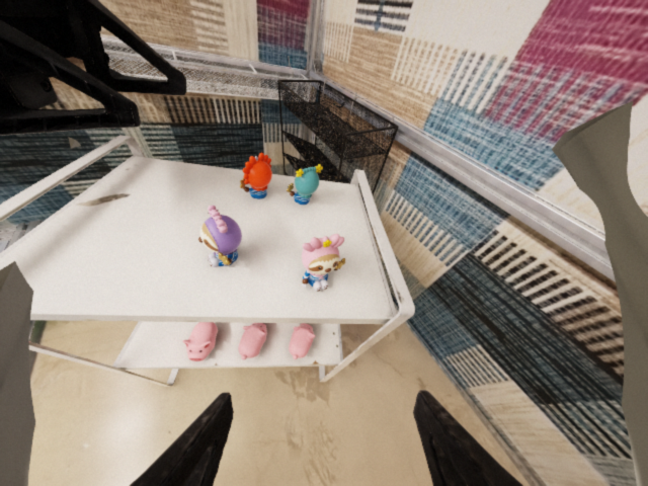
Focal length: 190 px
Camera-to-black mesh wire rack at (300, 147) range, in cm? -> About 54.5 centimeters
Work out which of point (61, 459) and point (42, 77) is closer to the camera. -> Point (42, 77)
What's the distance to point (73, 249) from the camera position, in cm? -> About 14.8 centimeters
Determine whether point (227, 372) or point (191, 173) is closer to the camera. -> Point (191, 173)
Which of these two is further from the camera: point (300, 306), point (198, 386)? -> Point (198, 386)
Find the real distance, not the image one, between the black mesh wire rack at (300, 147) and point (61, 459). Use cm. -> About 71.6 centimeters
